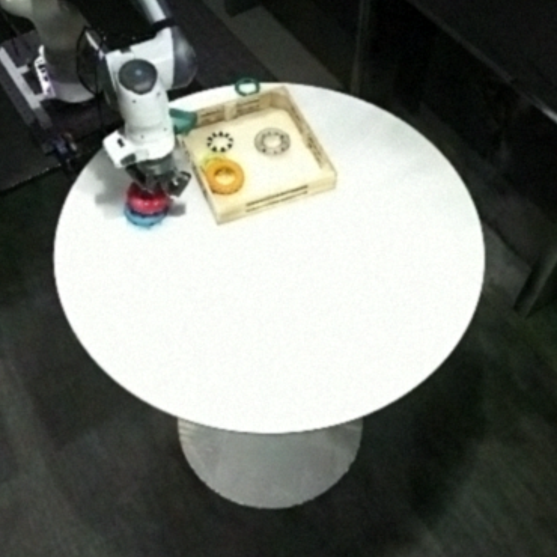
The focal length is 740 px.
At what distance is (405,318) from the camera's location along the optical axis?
1483 millimetres

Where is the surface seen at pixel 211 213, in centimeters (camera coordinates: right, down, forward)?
(-14.6, -14.3, 162.0)

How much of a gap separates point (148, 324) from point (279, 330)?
25.9cm

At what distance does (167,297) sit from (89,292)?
0.16 m

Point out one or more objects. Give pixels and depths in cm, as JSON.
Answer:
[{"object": "orange ring", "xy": [220, 187], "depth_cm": 162.4}, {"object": "box", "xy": [289, 179], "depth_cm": 167.0}, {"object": "clear ring", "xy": [280, 148], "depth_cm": 169.3}]

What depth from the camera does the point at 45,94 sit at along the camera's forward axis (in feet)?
6.22

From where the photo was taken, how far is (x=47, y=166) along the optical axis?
1.83 metres

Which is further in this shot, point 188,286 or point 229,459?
point 229,459

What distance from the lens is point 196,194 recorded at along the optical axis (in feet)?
5.40

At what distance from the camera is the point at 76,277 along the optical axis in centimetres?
152.4

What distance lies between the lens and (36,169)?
1.82m

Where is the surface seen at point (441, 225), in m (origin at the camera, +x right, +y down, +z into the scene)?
(0.352, -0.115, 1.610)

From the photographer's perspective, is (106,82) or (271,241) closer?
(106,82)

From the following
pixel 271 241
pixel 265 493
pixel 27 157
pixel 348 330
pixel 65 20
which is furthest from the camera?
pixel 265 493

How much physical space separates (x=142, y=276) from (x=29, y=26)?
103.5cm

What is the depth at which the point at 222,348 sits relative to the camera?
4.726 feet

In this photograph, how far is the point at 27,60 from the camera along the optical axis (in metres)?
1.94

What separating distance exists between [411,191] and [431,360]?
0.42m
